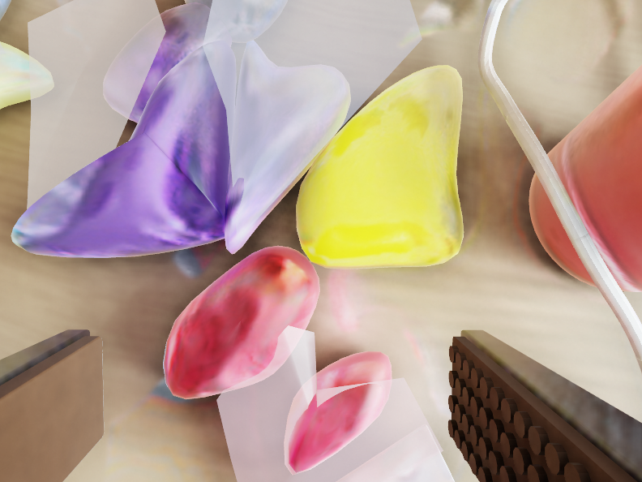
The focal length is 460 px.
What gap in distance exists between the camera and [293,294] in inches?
4.32

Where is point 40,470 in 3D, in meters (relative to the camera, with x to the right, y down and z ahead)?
(-0.042, 0.034, 0.069)

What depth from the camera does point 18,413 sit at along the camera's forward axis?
6.3 cm

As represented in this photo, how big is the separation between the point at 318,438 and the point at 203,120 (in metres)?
0.080

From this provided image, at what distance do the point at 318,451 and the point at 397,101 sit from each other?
0.085m

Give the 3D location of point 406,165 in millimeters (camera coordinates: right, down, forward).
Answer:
(20, -18, 107)

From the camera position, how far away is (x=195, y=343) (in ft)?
0.341

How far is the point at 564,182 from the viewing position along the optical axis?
0.371 feet

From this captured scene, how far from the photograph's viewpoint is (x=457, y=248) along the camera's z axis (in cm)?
11.7

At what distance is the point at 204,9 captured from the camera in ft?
0.415

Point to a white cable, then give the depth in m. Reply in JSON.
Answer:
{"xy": [493, 85], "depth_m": 0.125}

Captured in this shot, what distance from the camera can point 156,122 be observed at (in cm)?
10.5

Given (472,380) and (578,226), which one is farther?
(578,226)

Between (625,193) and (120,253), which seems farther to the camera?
(120,253)

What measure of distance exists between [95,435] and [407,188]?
82 mm

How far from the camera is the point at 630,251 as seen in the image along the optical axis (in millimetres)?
100
